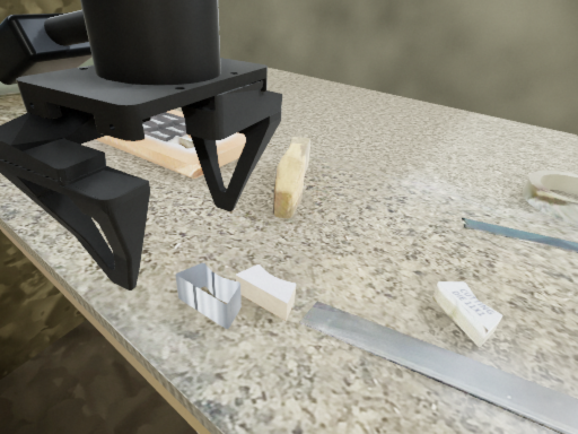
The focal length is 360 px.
the blue strip at pixel (487,228) camera depth = 386 mm
estimated 3D distance, the grey metal strip at pixel (526,405) to the blue strip at pixel (487,228) = 207 mm
larger camera distance the grey metal strip at pixel (526,405) or the wooden block at pixel (292,184) = the wooden block
the spot at pixel (117,66) ↔ the wooden block at pixel (292,184) distance = 237 mm
viewer distance to the spot at pixel (117,66) = 148 mm
